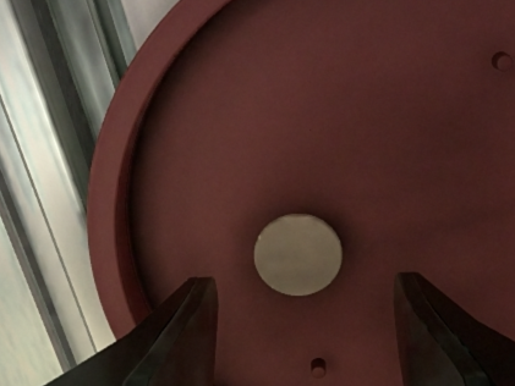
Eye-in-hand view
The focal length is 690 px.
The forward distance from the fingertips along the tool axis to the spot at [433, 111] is 3.3 centimetres.
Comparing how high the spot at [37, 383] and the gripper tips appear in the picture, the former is lower.
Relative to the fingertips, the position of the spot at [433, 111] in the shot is higher.
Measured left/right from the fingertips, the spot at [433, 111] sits 3.1 centimetres to the right.
